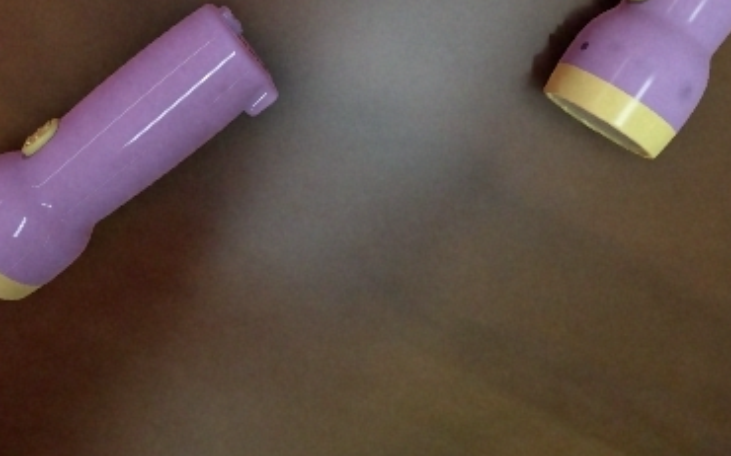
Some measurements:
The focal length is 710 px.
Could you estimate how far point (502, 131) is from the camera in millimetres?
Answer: approximately 266 mm
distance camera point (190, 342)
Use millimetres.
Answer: approximately 287 mm
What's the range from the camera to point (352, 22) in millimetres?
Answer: approximately 251 mm
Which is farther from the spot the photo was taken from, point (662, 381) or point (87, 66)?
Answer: point (662, 381)
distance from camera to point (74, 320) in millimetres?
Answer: approximately 282 mm
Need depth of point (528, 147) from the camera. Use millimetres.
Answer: approximately 268 mm
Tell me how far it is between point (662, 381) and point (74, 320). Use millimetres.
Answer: approximately 243 mm
